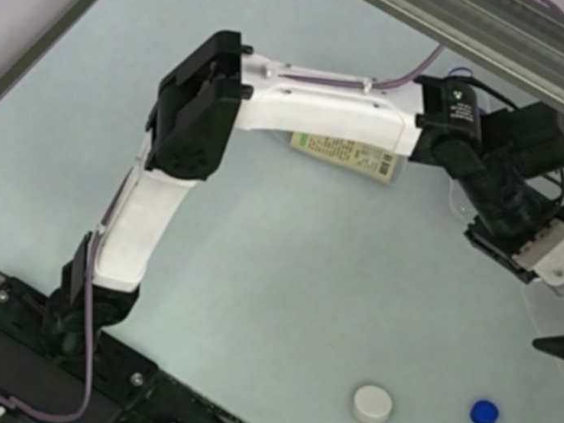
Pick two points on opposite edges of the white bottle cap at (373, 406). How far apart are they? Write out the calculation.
Physical span ≈ 4.2 cm
Opposite edges: (354, 396), (388, 414)
Span in the image = sqrt((388 - 354)^2 + (414 - 396)^2) = 38 px
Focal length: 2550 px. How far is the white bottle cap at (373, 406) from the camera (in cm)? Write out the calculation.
Depth = focal length * physical span / span in the image = 2550 * 4.2 / 38 = 281.8 cm
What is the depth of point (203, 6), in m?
3.148
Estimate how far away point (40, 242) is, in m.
2.877
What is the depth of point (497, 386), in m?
2.847
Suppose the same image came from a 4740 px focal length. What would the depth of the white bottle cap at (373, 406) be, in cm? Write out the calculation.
Depth = focal length * physical span / span in the image = 4740 * 4.2 / 38 = 523.9 cm
